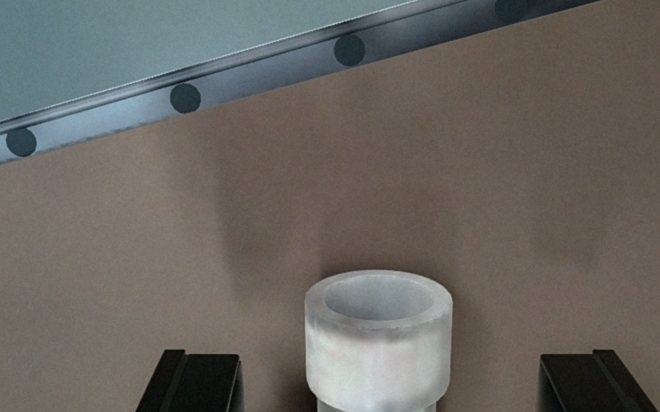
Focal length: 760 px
> Determine whether the spot at (x=582, y=60) is positioned at a distance of less than 20 inches from the camera. Return a boolean.
true
> how far is it the spot at (x=582, y=60) to the spot at (x=631, y=236)
A rough figure will do.
~2 inches
> Along the viewing direction, how far away is the spot at (x=546, y=6)? A rough figure will do.
That's 7 inches.
> What's the length of the vector from the spot at (x=651, y=373) to the spot at (x=50, y=213)? A rough figure will do.
Close to 6 inches.
